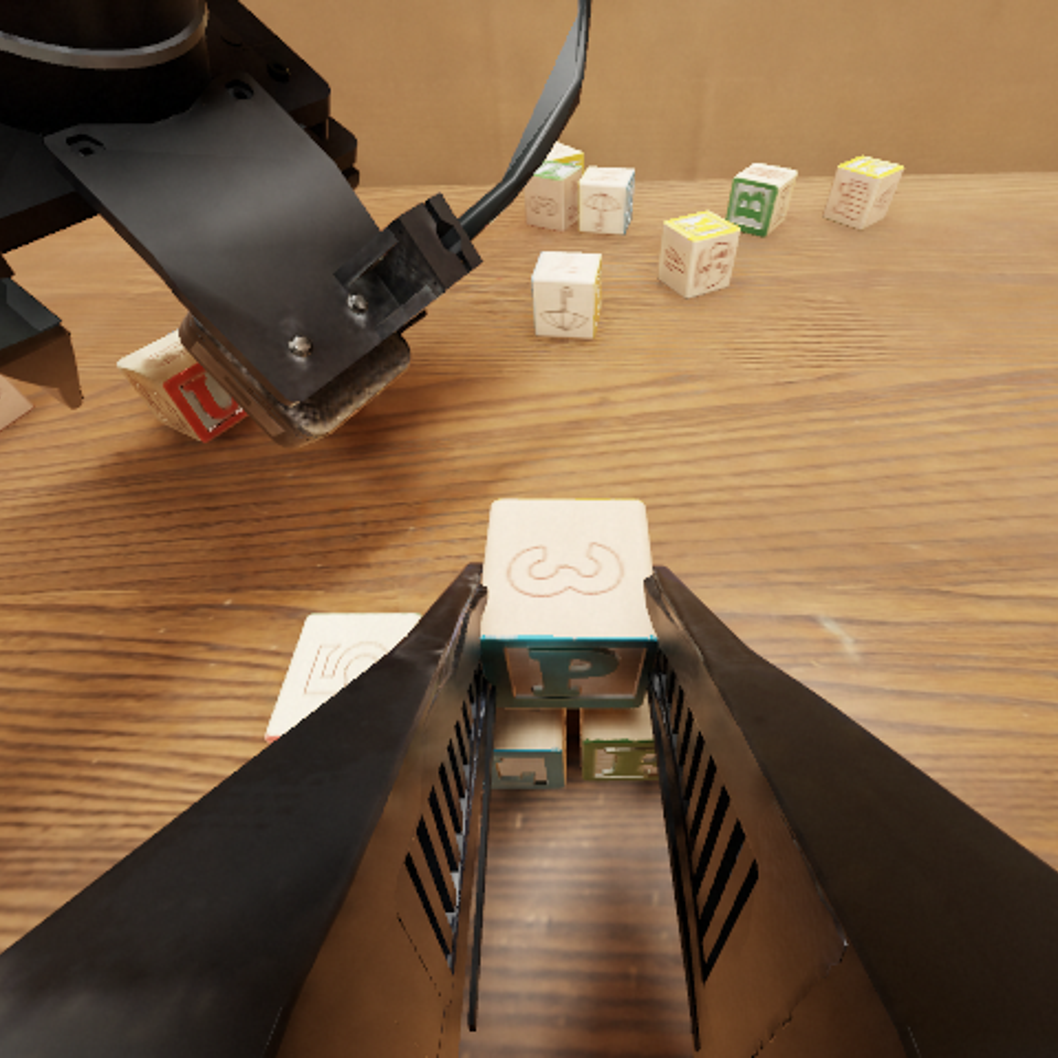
Longest side of the alphabet block at (571,560) — how long, in centimeters?
Answer: It measures roughly 4 centimetres.
What does the toy block at (576,303) measure across, in centimeters?
Answer: Probably around 3 centimetres.
Determine whether the alphabet block at (571,560) is narrower than 5 centimetres.
Answer: Yes.
